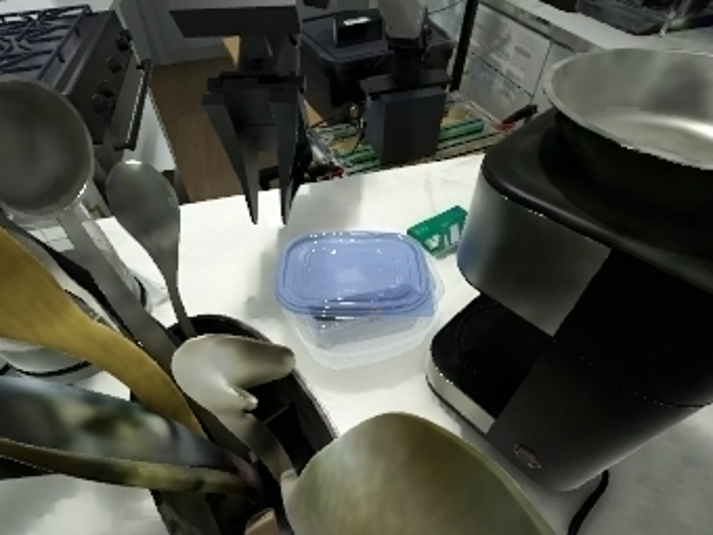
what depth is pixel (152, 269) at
51.0 cm.
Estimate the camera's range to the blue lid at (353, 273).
41.1 cm.
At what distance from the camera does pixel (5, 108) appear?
20.0 cm.
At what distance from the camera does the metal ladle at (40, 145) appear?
21.9 cm.
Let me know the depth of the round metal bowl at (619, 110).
26.1 cm.
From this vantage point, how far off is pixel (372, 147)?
102.3 cm.
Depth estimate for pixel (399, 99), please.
86.7 cm.
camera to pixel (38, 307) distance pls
19.2 cm.
